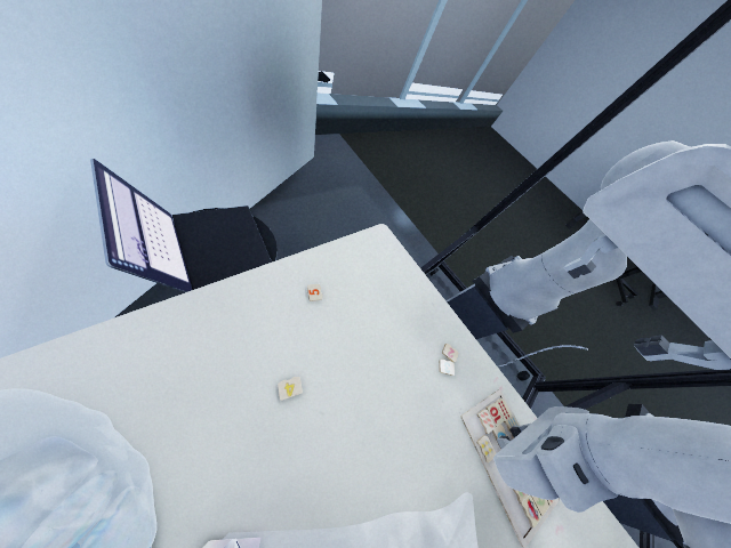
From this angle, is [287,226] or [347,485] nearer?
[347,485]

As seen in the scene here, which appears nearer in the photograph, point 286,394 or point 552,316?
point 286,394

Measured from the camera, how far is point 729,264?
149mm

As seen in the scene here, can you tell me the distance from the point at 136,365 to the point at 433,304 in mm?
559

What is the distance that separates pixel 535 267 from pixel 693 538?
41.0 cm

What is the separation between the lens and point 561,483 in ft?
0.919

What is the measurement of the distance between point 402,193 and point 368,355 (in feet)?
6.154

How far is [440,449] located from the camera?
39.7 cm

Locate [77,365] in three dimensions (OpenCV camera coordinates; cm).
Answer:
(-39.1, 12.5, 29.6)

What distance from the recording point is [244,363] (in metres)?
0.360

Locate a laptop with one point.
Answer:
(207, 244)

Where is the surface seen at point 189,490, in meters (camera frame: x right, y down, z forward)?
(-0.224, 0.275, 0.276)

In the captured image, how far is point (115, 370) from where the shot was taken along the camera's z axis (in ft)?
1.004

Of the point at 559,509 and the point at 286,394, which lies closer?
the point at 286,394

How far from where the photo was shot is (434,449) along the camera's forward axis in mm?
393

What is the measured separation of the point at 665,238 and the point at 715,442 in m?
0.229

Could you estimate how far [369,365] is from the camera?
1.396 feet

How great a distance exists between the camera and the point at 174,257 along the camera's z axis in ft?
1.974

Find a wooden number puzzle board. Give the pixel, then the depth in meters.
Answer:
(511, 502), 0.391 meters
